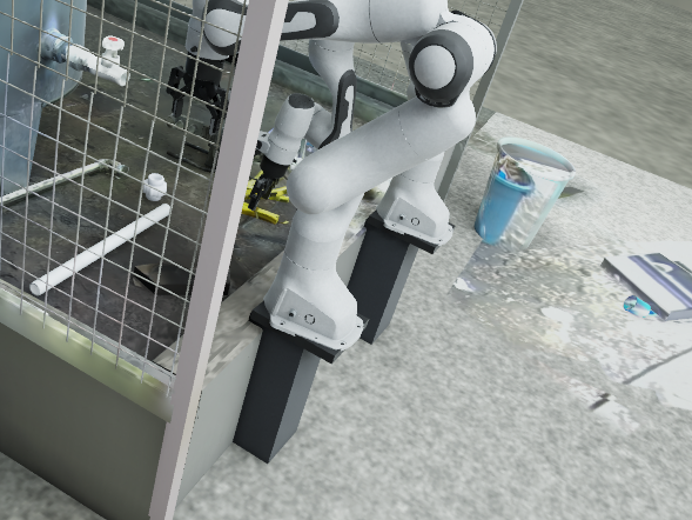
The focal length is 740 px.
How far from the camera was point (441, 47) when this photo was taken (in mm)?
1159

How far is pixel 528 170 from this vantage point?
2.780 meters

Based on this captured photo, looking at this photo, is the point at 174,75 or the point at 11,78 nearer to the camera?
the point at 174,75

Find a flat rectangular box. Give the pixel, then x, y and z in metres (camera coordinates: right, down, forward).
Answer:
(660, 273), at (1.267, 0.055, 3.072)

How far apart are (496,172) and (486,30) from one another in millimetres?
1657

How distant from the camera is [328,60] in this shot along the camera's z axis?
1816 millimetres

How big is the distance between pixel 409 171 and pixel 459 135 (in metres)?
0.699

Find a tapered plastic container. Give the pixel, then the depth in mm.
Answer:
[514, 213], 2894 mm

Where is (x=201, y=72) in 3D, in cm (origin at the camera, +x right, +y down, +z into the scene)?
(-28.3, -36.8, 144.8)

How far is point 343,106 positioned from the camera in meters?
1.884

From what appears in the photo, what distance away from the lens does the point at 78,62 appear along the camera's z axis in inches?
68.42

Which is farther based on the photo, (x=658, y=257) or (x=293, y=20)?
(x=658, y=257)

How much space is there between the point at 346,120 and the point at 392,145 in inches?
25.08

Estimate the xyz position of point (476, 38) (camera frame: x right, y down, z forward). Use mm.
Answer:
(209, -356, 1210)

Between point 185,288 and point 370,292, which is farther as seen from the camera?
point 370,292

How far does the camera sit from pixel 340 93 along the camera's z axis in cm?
185.6

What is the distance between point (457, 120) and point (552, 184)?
1.663m

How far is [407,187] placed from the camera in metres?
2.001

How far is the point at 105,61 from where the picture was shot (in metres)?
1.711
